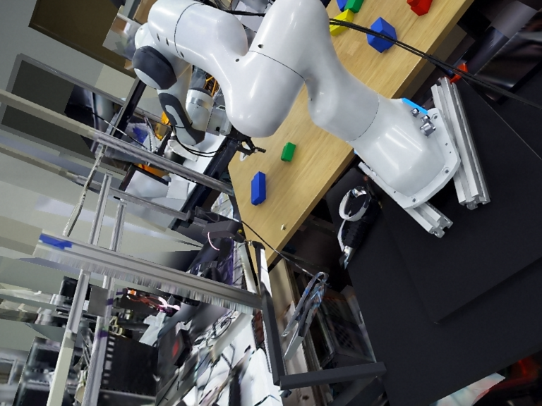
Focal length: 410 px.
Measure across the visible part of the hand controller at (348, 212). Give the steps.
Actual span ≈ 8.2 cm
Endpoints: (339, 207), (367, 223)
Span in the image = √((367 - 339)² + (223 - 207)²) = 32 px
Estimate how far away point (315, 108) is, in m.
0.738
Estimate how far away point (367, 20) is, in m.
1.362
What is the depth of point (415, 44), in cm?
110.5
